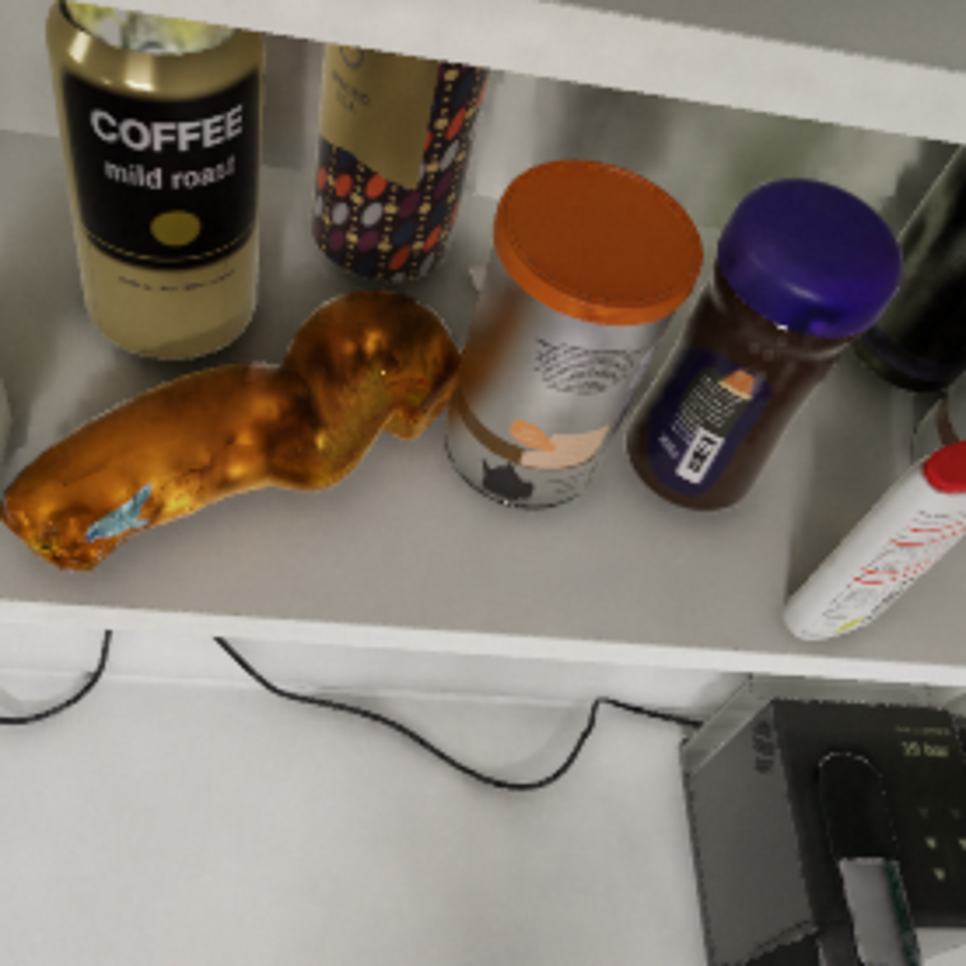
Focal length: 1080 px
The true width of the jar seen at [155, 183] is 7 cm.
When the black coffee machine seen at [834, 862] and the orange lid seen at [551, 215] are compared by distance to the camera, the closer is the orange lid.
